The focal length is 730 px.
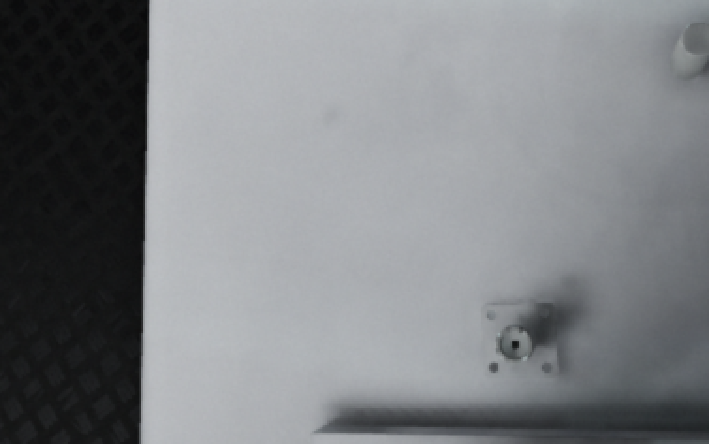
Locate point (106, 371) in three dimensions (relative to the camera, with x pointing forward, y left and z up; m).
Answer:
(0.213, 0.070, -0.042)

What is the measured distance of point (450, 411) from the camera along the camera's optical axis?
0.178 m

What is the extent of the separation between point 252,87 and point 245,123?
1.0cm

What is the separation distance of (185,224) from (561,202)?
0.100 meters

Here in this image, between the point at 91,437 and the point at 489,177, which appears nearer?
the point at 489,177

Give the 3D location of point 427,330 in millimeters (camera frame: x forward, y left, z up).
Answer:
(181, -18, -27)

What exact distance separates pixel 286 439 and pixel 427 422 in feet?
0.121

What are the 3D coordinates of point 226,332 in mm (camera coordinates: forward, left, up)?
(197, 33, -29)

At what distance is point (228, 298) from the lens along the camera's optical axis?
0.197 metres

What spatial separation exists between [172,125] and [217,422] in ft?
0.267

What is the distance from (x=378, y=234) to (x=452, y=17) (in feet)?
0.194

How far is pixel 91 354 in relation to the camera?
0.215 m

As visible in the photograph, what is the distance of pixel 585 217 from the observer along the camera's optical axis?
6.80 inches

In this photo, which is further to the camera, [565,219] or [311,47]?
[311,47]

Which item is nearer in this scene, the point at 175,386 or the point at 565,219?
the point at 565,219

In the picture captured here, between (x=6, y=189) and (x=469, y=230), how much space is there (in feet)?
0.470

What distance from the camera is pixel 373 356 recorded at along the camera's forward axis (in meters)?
0.185

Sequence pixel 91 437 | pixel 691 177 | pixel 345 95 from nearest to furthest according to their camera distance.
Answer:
pixel 691 177
pixel 345 95
pixel 91 437

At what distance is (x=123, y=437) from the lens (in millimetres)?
210

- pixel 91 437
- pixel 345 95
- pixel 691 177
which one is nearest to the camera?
pixel 691 177

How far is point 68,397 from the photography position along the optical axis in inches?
8.51

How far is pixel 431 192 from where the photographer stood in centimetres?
18.4

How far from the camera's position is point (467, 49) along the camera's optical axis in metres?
0.184
